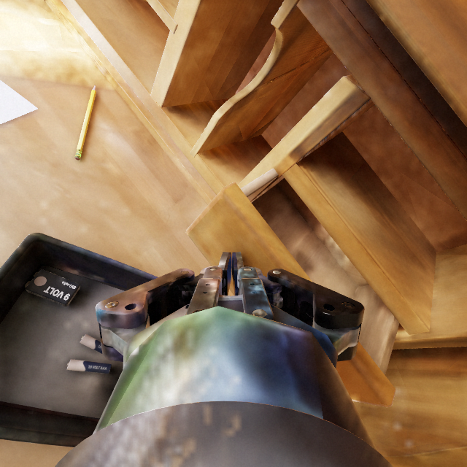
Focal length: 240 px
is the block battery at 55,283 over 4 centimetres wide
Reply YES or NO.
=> NO
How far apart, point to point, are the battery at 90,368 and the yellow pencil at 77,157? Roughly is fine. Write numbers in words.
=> twenty-nine centimetres
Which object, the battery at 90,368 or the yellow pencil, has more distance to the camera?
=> the yellow pencil
